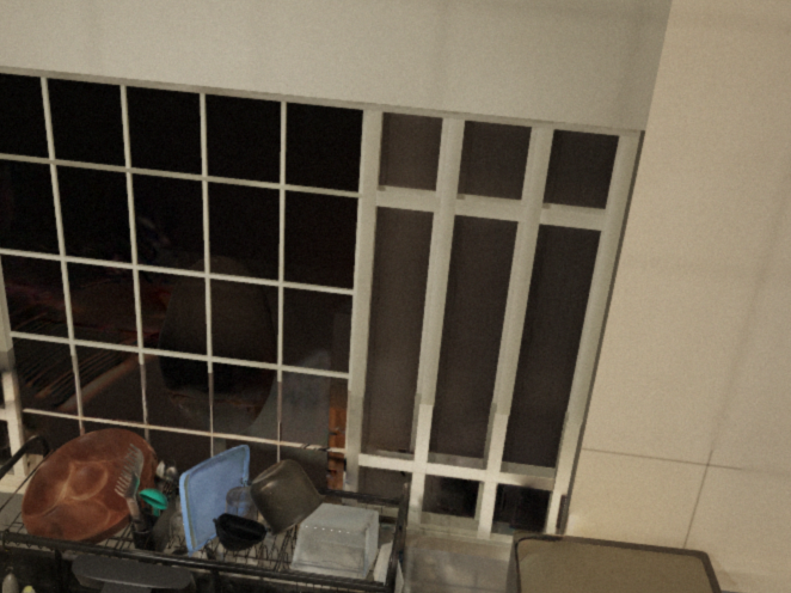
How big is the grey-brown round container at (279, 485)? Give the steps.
Physical span ≈ 11.9 cm
Opposite edges: (259, 512), (309, 478)
Span in pixels = sqrt((309 - 259)^2 + (512 - 478)^2) = 60 px
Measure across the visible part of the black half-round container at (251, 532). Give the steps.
Physical span ≈ 10.1 cm
Opposite edges: (216, 532), (266, 532)
Span in pixels = 266 - 216 = 50 px
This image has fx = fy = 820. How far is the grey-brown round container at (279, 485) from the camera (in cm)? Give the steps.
Distance from the camera = focal length * physical span / span in pixels = 820 * 11.9 / 60 = 162.6 cm
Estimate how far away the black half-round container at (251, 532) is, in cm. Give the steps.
Distance from the camera = focal length * physical span / span in pixels = 820 * 10.1 / 50 = 165.6 cm
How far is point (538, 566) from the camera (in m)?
1.746
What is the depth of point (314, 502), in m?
1.679
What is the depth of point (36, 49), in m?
1.557
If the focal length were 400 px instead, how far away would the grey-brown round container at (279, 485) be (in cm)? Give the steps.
Distance from the camera = focal length * physical span / span in pixels = 400 * 11.9 / 60 = 79.3 cm
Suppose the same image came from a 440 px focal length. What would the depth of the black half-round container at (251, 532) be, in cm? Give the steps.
Distance from the camera = focal length * physical span / span in pixels = 440 * 10.1 / 50 = 88.9 cm
